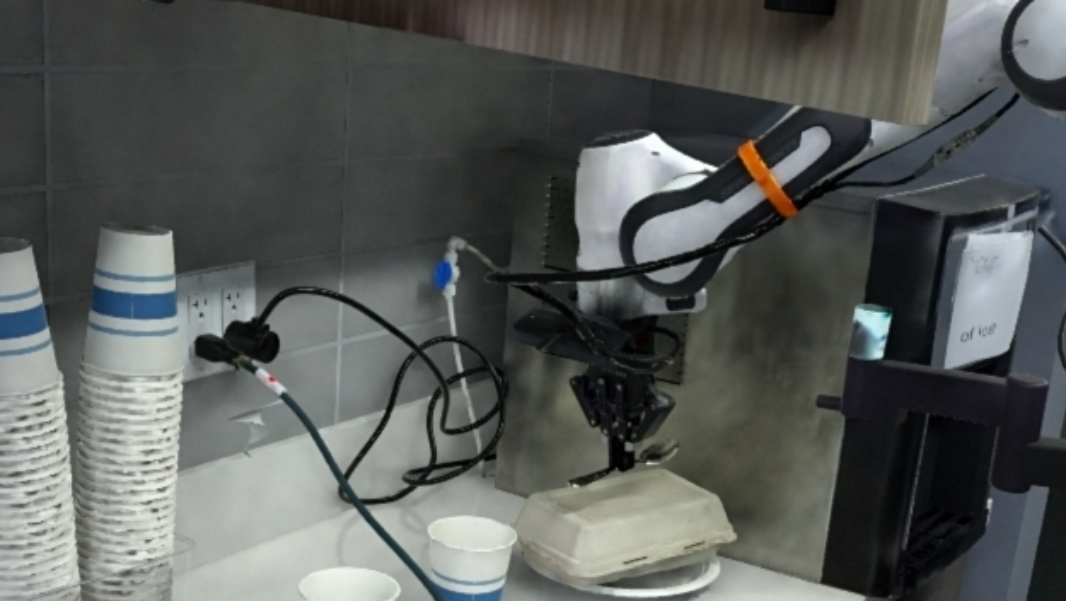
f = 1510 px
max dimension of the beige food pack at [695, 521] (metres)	0.23
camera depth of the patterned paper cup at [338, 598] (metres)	1.38
